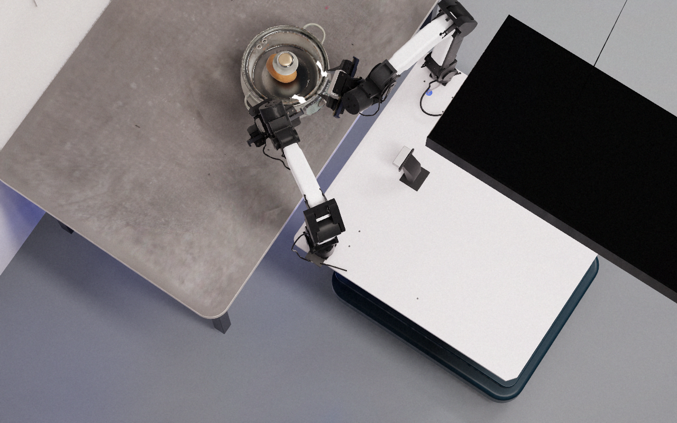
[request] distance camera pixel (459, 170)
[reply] 453 centimetres
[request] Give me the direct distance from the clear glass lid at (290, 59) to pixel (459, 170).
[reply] 56 centimetres
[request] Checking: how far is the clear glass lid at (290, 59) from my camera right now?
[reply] 442 centimetres
